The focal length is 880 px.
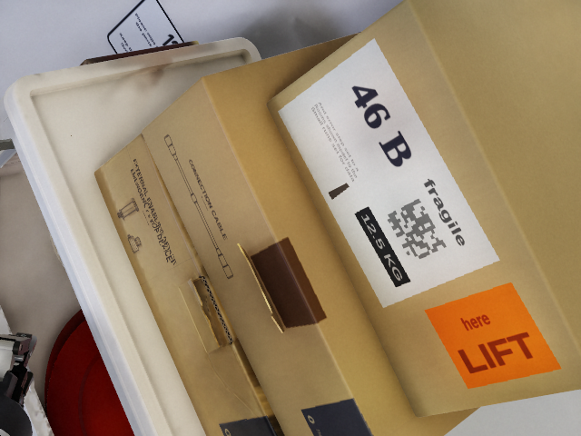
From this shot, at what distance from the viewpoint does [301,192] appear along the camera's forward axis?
64.8 centimetres

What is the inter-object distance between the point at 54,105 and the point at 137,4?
0.372 metres

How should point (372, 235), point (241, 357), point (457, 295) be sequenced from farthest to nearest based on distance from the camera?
1. point (241, 357)
2. point (372, 235)
3. point (457, 295)

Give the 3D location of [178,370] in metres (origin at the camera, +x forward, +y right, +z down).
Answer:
(0.782, -0.100, 0.136)

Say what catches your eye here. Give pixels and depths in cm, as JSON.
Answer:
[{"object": "brown cardboard box", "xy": [184, 326], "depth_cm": 74.7}, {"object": "red plate", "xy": [73, 325], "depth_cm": 101.3}]

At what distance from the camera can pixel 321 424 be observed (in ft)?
2.151

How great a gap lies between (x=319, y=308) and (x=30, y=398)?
447mm

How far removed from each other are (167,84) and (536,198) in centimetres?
45.1

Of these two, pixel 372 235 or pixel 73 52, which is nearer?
pixel 372 235

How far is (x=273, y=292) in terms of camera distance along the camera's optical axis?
64.4 centimetres

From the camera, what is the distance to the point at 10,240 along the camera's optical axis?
1.011m

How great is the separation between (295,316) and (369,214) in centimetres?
9.3

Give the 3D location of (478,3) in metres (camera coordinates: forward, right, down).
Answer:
(0.564, 0.121, -0.138)

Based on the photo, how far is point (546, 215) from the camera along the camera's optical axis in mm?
538

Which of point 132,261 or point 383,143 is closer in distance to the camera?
point 383,143

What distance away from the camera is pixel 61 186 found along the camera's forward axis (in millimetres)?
758

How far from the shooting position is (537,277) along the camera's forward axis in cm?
52.3

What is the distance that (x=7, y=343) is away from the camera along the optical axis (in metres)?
0.734
